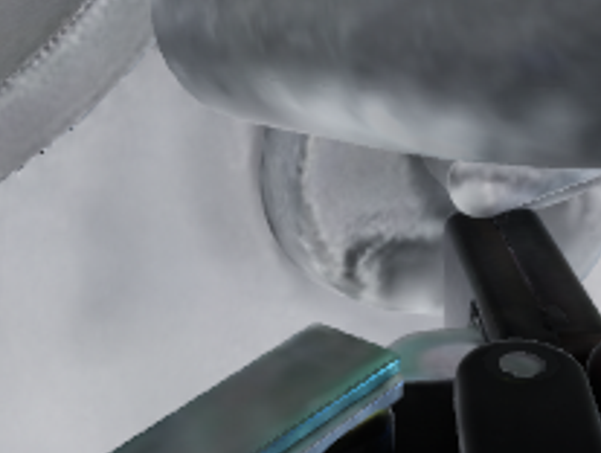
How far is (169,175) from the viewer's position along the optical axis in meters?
0.20

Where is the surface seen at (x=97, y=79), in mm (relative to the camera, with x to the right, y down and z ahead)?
(-29, -21, 187)

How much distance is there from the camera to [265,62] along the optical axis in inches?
3.36

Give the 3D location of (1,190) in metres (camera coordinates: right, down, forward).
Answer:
(-0.043, -0.005, 0.186)

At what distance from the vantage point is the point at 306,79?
82 millimetres

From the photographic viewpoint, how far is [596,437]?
0.11 meters

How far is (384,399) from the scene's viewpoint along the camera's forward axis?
0.12 m

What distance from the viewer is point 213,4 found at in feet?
0.29

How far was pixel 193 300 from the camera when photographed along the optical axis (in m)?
0.20

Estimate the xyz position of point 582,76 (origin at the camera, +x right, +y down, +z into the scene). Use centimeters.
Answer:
(1.4, -0.7, 6.6)

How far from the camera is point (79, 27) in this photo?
0.18 metres

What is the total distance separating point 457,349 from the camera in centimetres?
13.9
